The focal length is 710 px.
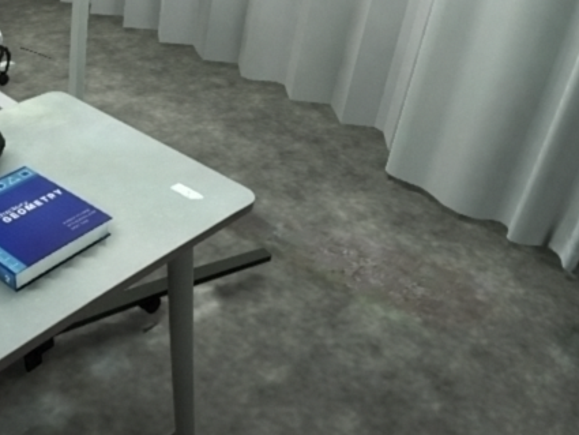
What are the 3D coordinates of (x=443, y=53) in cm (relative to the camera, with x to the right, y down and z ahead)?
(59.5, -64.8, 268.2)

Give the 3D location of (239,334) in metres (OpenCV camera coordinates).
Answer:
(-0.153, 0.351, 2.103)

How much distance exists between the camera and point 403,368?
2.099 metres

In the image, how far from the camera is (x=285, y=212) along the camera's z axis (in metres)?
2.704

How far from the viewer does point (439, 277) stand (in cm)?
252.7

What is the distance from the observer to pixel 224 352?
2.030m

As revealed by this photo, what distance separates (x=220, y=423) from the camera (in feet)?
5.931

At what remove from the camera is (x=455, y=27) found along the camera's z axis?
102.93 inches

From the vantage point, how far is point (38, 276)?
1041 mm

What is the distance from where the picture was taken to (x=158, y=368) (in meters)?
1.931

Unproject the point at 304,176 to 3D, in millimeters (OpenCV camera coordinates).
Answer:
(62, -171, 2953)

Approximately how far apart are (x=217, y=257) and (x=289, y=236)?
30.8cm

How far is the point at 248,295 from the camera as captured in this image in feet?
7.423
